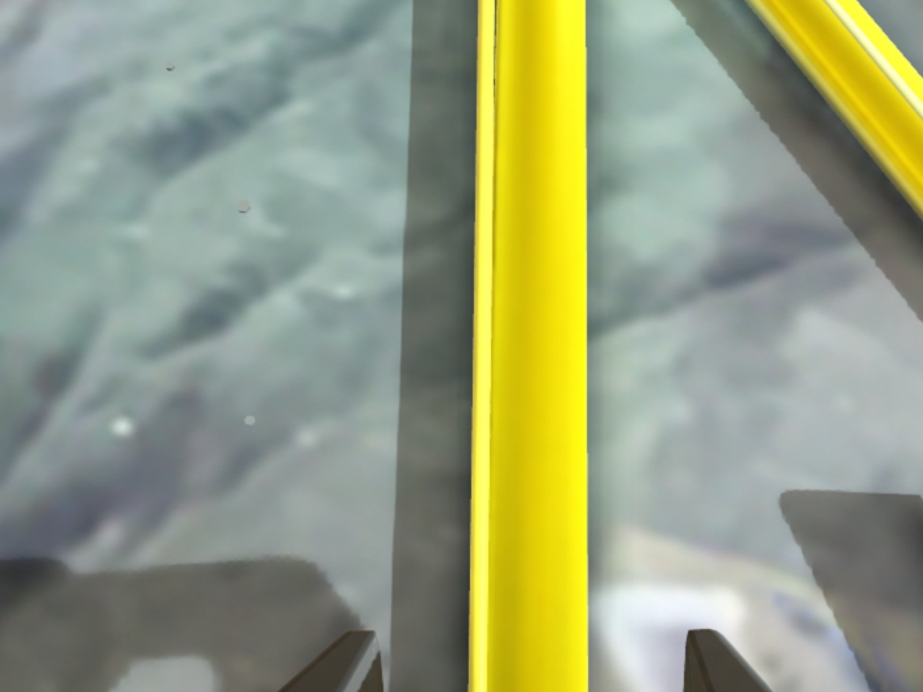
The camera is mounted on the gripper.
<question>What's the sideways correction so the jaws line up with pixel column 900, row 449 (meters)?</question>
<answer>right by 0.048 m</answer>
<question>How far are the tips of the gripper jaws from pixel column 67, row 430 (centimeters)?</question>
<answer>about 7.9 cm</answer>
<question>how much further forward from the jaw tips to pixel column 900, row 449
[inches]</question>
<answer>about 1.7 in</answer>
